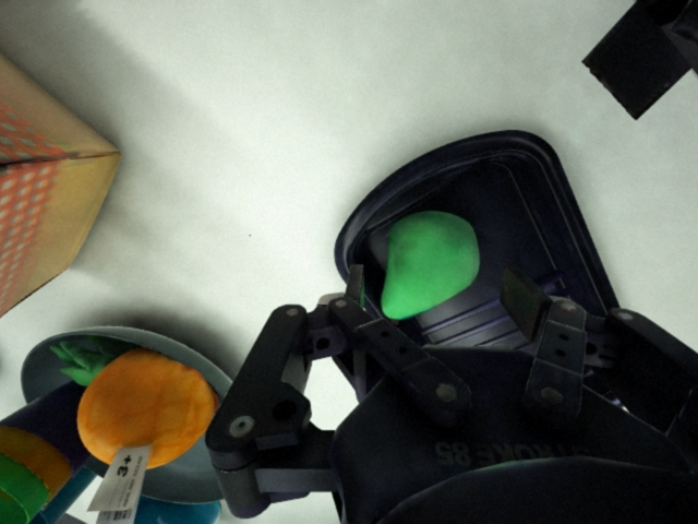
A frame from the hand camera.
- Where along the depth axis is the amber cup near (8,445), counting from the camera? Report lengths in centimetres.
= 25.0
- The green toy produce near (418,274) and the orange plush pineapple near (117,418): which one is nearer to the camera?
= green toy produce
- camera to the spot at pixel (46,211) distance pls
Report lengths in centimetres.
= 21.3
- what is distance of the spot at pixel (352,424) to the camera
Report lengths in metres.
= 0.073
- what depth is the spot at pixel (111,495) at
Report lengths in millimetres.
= 198
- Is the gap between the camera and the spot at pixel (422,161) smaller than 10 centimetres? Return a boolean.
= false
